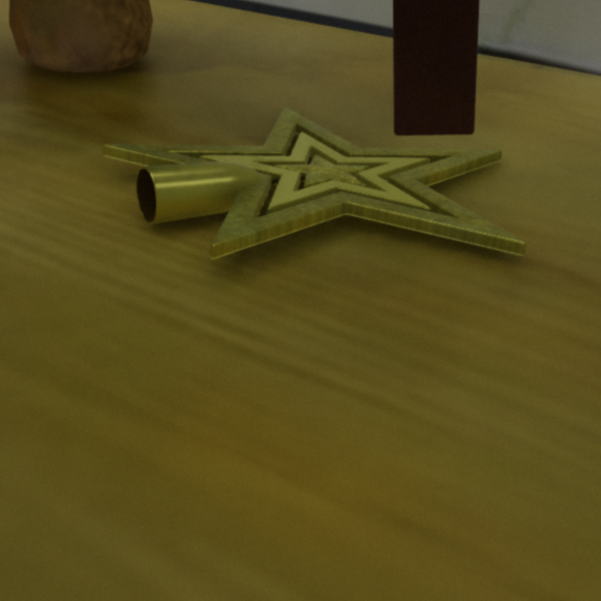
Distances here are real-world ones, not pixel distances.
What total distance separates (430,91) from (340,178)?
0.08 m

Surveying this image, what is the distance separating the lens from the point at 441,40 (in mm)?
231

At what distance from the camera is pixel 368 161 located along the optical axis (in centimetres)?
33.4

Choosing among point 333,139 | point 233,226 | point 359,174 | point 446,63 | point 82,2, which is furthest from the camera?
point 82,2

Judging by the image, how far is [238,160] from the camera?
32.4cm

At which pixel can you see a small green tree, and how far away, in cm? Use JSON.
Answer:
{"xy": [62, 26], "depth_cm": 43.9}

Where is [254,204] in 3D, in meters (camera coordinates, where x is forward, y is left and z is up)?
(0.287, 0.014, 0.030)

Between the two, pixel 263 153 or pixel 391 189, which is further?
pixel 263 153

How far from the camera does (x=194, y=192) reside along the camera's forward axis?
29.2cm

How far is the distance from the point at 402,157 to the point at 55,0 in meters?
0.20

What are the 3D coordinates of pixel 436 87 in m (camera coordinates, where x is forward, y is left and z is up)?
(0.237, -0.035, 0.055)

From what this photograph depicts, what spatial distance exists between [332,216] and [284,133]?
0.250ft

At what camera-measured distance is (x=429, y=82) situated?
9.32 inches

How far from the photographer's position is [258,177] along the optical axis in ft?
1.00

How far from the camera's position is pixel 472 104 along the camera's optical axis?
0.24 metres

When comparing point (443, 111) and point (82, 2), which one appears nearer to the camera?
point (443, 111)

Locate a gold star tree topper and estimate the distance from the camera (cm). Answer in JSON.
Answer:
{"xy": [337, 168], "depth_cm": 32.5}

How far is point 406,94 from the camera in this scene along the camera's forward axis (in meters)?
0.24

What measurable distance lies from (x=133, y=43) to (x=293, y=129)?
0.454 feet
